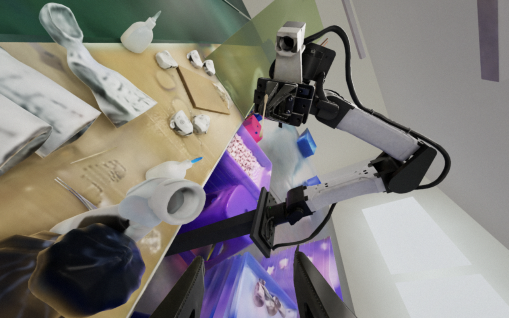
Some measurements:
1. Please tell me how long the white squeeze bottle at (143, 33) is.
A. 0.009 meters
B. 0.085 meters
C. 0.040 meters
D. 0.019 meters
B. 0.085 meters
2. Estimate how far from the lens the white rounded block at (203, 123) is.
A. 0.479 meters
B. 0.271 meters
A. 0.479 meters
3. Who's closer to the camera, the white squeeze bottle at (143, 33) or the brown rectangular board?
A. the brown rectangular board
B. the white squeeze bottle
B. the white squeeze bottle
